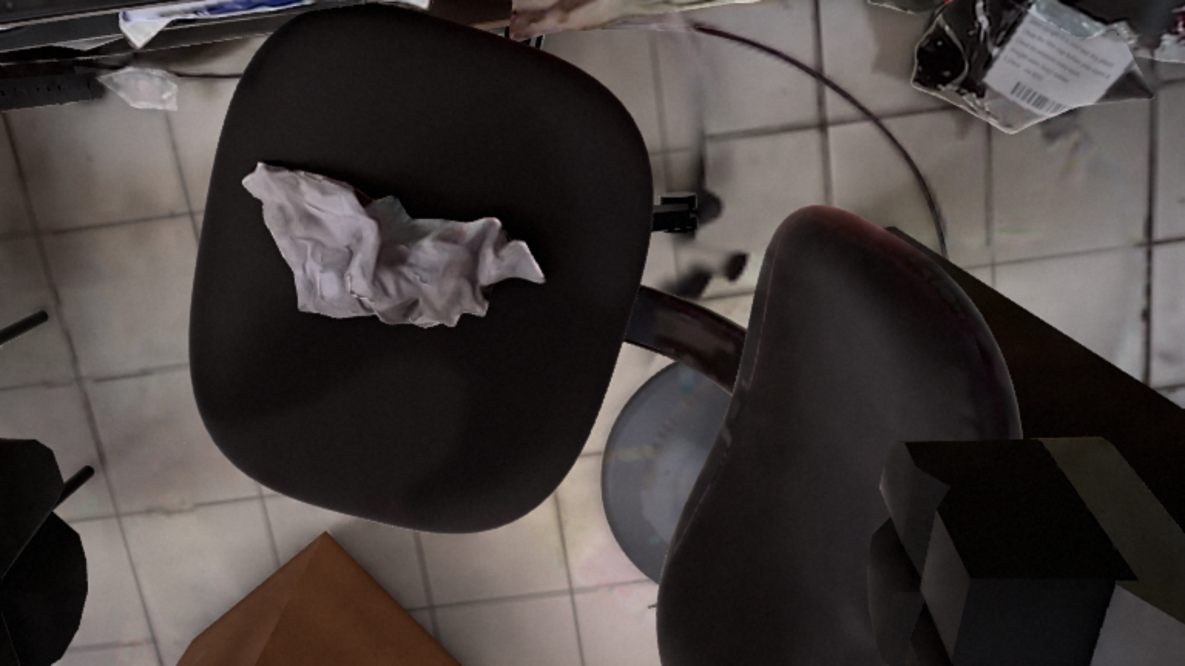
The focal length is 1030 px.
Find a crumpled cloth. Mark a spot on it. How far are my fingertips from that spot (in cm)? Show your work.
Where the fingertips would meet: at (475, 501), depth ≈ 8.0 cm
Crumpled cloth: at (347, 238), depth ≈ 86.7 cm
Forward = object depth - fingertip depth = 86.7 - 8.0 = 78.7 cm
Right of the fingertips ≈ -19.7 cm
Down from the fingertips ≈ -9.3 cm
Straight-line distance = √(forward² + right² + down²) = √(78.7² + (-19.7)² + (-9.3)²) = 81.7 cm
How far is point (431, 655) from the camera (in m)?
1.527
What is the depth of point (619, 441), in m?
1.452
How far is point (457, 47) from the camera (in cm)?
84.6
